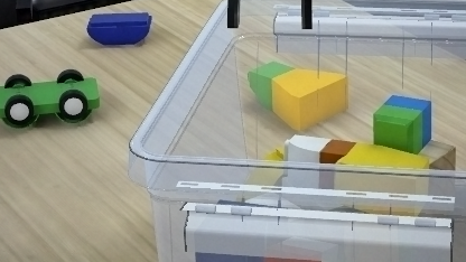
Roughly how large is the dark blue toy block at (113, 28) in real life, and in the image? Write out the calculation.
Physical span ≈ 6.4 cm
Endpoints: (86, 28), (149, 28)
Span in pixels = 149 - 86 = 63 px
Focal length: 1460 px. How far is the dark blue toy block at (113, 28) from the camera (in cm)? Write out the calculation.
Distance from the camera = focal length * physical span / span in pixels = 1460 * 6.4 / 63 = 148.3 cm
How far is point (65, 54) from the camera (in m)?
1.469
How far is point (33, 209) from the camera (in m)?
1.152
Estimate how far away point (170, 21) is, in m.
1.548
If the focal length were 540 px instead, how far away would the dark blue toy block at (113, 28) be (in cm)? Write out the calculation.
Distance from the camera = focal length * physical span / span in pixels = 540 * 6.4 / 63 = 54.9 cm
